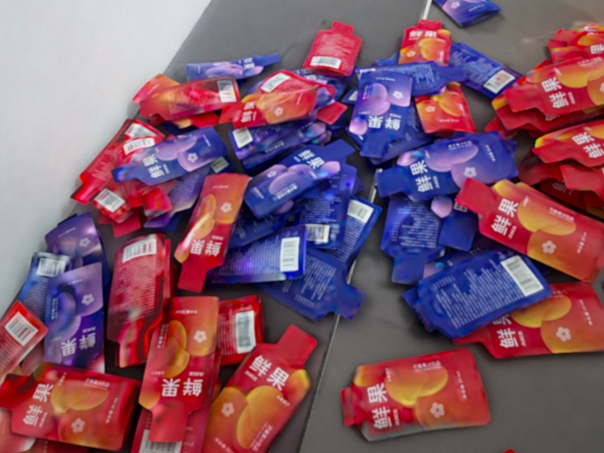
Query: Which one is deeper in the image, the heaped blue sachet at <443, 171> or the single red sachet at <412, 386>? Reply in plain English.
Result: The heaped blue sachet, I'd say.
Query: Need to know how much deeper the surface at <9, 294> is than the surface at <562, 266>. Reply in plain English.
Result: Looks like 0.107 metres.
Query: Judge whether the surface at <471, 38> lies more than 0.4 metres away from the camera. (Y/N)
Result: Y
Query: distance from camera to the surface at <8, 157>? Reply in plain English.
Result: The surface at <8, 157> sits about 0.485 metres away.
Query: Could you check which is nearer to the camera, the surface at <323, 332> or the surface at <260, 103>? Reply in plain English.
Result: Going with the surface at <323, 332>.
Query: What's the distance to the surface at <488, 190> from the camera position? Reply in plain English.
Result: 0.442 metres.
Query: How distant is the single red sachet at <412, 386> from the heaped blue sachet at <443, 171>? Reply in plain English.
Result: roughly 0.222 metres
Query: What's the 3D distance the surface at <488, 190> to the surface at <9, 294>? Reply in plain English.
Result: About 0.562 metres, straight-line.
